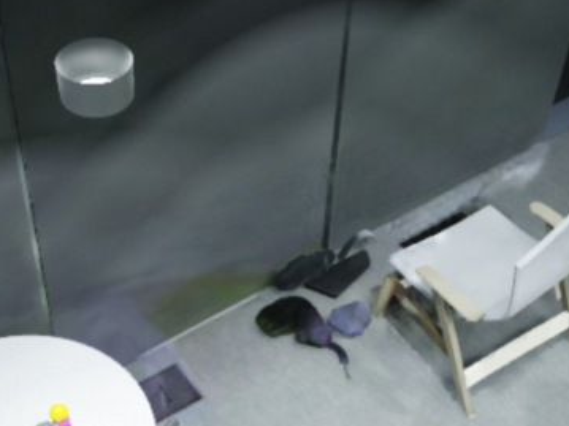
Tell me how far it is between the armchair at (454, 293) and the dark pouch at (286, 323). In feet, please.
2.8 feet.
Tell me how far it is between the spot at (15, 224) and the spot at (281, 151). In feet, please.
4.1 feet.
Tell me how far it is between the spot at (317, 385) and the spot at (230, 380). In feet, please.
1.3 feet.
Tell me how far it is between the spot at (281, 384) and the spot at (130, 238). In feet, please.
3.3 feet.
